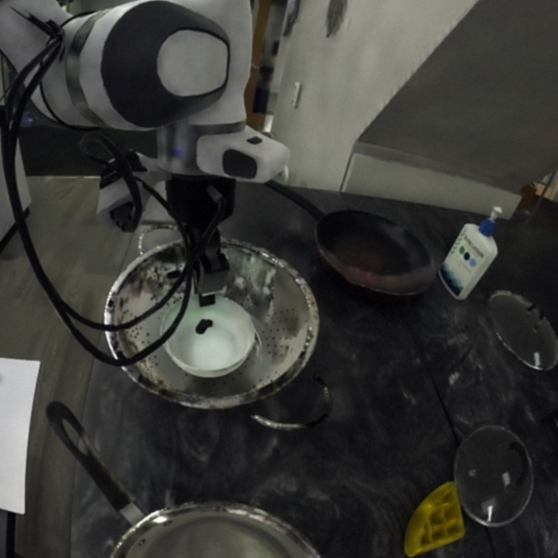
**Can you estimate how far the frying pan at (382, 256) is from the steel pot at (232, 556)?**
605 mm

**Give the 3D distance separating the round glass lid at (533, 333) and the toy waffle at (443, 524).**
467 mm

**Work out whether the round glass lid at (533, 333) or the toy waffle at (443, 524) is the more distant one.**
the round glass lid

